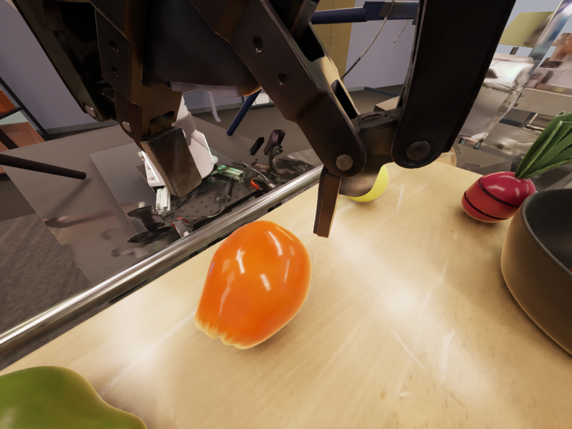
From where the camera sits, does the orange-red toy apple located at (x=271, y=295) lie nearer than the spot at pixel (x=176, y=90)? (yes/no)
Answer:
No
Please report the distance between the lens and the red radish toy located at (x=497, y=184). Answer in cm. Roughly is fine.
Answer:
Roughly 21 centimetres
Looking at this photo, what's the depth of the spot at pixel (x=39, y=404) in cm? Roughly is fine.
Answer:
Roughly 9 centimetres
Taking 20 centimetres as the threshold, is the spot at pixel (x=258, y=247) beyond it from the camera? (yes/no)
Answer:
No
Estimate the distance between the camera and the spot at pixel (x=550, y=260). Answer in cm. Roughly is fine.
Answer:
Roughly 12 centimetres
Is the spot at pixel (x=385, y=148) or is the spot at pixel (x=220, y=155) the farther one from the camera?
Answer:
The spot at pixel (x=220, y=155)
